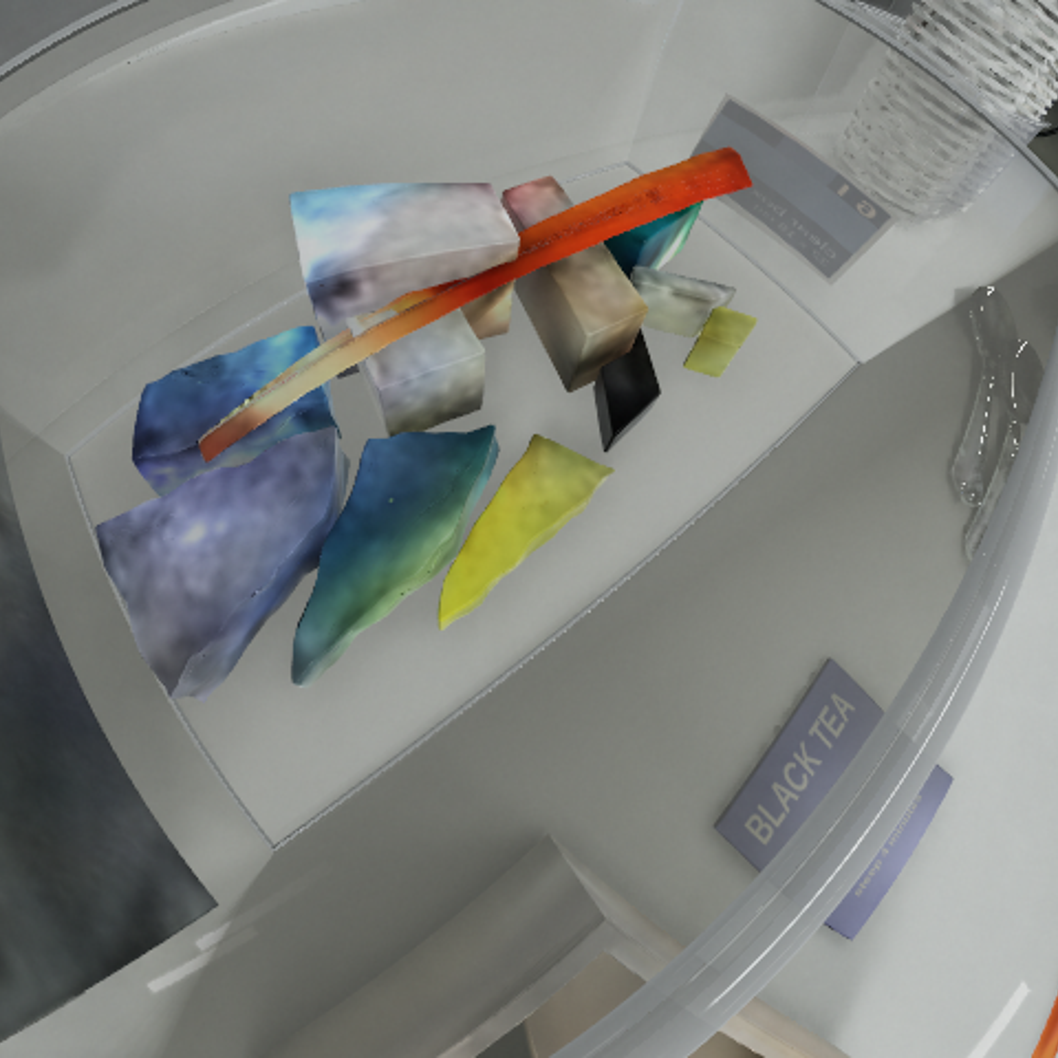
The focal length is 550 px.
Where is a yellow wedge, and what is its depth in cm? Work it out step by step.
Pixel: (527, 497)
Opposite edges: (438, 629), (574, 452)
Size in the image = √((574 - 438)² + (629 - 452)²) = 223 px
Physical size ≈ 6.1 cm
Distance from the camera = focal length × physical size / size in the image = 550 × 6.1 / 223 = 15.0 cm
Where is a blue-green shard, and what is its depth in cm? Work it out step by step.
Pixel: (437, 479)
Opposite edges: (330, 528), (438, 573)
Size in the image = √((438 - 330)² + (573 - 528)²) = 117 px
Physical size ≈ 3.0 cm
Distance from the camera = focal length × physical size / size in the image = 550 × 3.0 / 117 = 14.1 cm
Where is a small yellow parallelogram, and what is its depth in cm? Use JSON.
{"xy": [719, 353], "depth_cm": 17.3}
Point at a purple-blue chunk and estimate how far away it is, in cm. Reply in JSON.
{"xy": [199, 543], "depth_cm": 11.6}
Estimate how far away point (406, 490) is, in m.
0.14
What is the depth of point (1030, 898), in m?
0.14
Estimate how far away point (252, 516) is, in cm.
12.1
